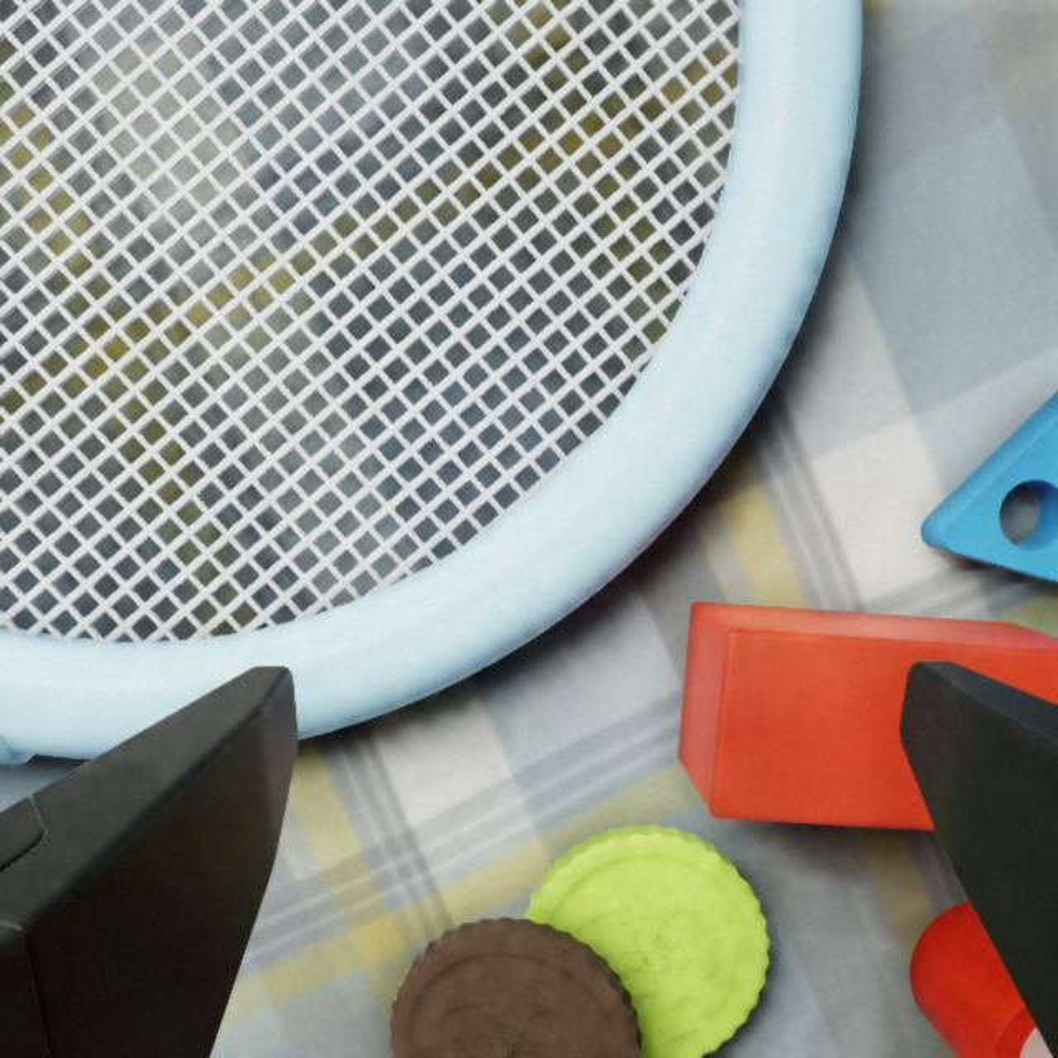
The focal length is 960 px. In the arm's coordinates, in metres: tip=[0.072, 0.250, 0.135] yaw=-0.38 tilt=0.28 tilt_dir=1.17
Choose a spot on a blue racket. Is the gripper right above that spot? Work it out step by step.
Blue racket: pixel (600, 519)
Spot straight below the gripper: (564, 617)
Gap right in the image ≈ 0.004 m
Gap up in the image ≈ 0.019 m
Image right, in the arm's axes = (cos(yaw), sin(yaw)) = (cos(-0.38), sin(-0.38)) = (0.929, -0.371)
Image up, in the arm's axes = (-sin(yaw), cos(yaw)) = (0.371, 0.929)
Move = gap right × image right + gap up × image up = 0.004 × (0.929, -0.371) + 0.019 × (0.371, 0.929) = (0.011, 0.016) m
New position = tip + move = (0.072, 0.250) + (0.011, 0.016) = (0.083, 0.266) m
Length of the move = √(0.011² + 0.016²) = 0.019 m
Lined up (within 0.02 m)? 0.019 < 0.02, so yes
